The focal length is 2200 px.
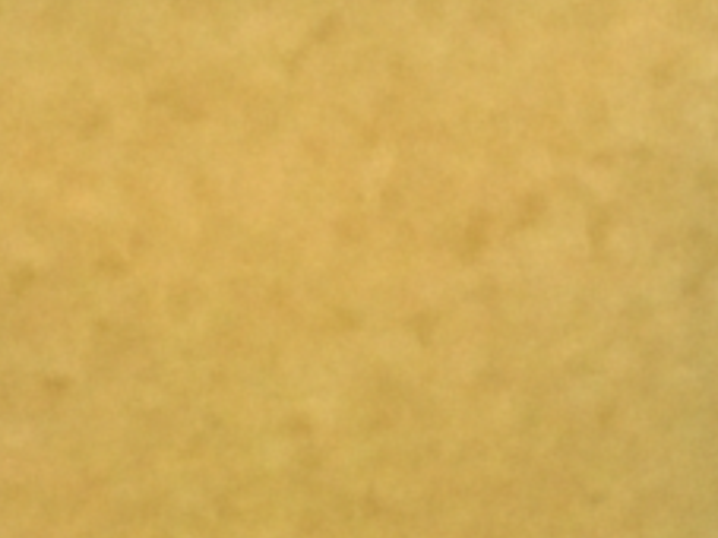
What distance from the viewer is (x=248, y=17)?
13.6 centimetres

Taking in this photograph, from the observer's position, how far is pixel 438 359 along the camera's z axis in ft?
0.466

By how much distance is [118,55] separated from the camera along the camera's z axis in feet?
0.448

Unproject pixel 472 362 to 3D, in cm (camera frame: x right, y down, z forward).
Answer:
(0.7, 0.6, 14.2)

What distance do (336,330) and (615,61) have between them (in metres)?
0.025

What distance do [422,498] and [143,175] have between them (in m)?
0.028

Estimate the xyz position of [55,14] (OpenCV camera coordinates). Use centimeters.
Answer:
(-1.9, -1.6, 13.6)

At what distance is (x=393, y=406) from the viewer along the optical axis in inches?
5.62

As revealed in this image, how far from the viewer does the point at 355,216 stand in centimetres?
14.0

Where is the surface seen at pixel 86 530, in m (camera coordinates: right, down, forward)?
(-0.018, 0.017, 0.144)

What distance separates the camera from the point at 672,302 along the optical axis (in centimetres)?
14.2

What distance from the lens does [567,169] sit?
140 mm

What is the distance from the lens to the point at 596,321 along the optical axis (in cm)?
14.2

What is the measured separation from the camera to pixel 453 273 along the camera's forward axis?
0.141 m
